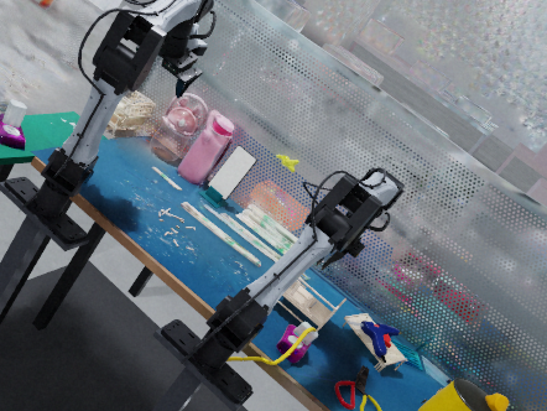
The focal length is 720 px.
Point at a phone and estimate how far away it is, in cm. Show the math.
Pixel: (238, 160)
Endpoints: (217, 191), (248, 151)
Size in pixels = sqrt((248 - 217)^2 + (191 - 151)^2) = 51 px
Physical size ≈ 14.2 cm
Depth = focal length * physical size / size in pixels = 720 * 14.2 / 51 = 200.5 cm
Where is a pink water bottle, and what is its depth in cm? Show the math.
Pixel: (197, 160)
Endpoints: (194, 141), (222, 156)
Size in pixels = sqrt((222 - 194)^2 + (156 - 141)^2) = 32 px
Physical size ≈ 9.2 cm
Depth = focal length * physical size / size in pixels = 720 * 9.2 / 32 = 207.0 cm
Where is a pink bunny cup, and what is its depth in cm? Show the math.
Pixel: (178, 124)
Endpoints: (162, 159), (196, 95)
Size in pixels = sqrt((196 - 162)^2 + (159 - 95)^2) = 72 px
Physical size ≈ 21.2 cm
Depth = focal length * physical size / size in pixels = 720 * 21.2 / 72 = 212.0 cm
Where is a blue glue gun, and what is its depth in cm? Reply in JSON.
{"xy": [385, 331], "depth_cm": 181.6}
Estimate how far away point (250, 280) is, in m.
1.79
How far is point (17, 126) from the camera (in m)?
1.72
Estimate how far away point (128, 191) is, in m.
1.82
